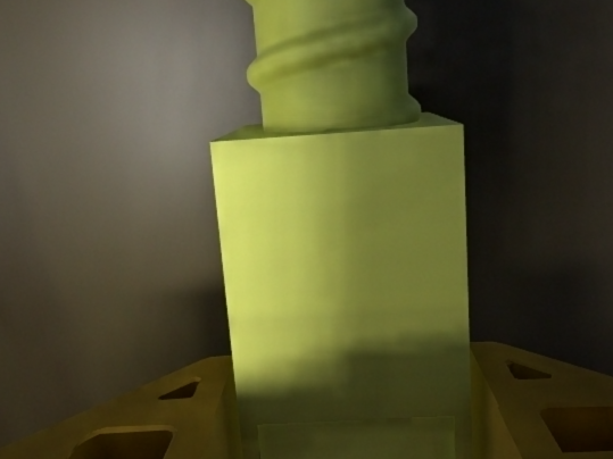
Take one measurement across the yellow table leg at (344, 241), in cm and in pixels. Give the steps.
Physical size ≈ 3.0 cm
Edge pixels: (220, 245), (466, 238)
Size in the image = √((466 - 220)² + (245 - 238)²) = 246 px
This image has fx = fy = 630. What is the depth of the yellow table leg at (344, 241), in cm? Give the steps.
Distance = focal length · physical size / size in the image = 630 · 3.0 / 246 = 7.7 cm
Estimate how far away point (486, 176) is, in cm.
12.0
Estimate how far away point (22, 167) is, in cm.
12.2
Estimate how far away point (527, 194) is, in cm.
12.1
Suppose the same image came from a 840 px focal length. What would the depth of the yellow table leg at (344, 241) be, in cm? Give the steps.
Distance = focal length · physical size / size in the image = 840 · 3.0 / 246 = 10.2 cm
